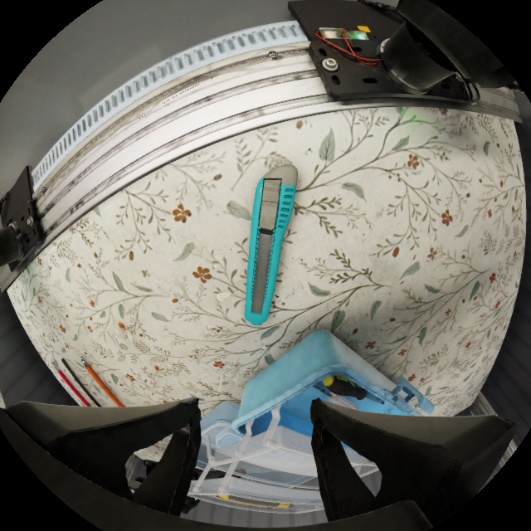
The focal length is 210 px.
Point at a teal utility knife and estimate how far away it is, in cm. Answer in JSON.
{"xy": [272, 189], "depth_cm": 16.8}
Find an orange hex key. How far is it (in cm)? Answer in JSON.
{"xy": [95, 378], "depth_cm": 27.9}
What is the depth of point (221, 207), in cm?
19.0
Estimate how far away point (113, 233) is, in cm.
20.0
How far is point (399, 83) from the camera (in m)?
0.123
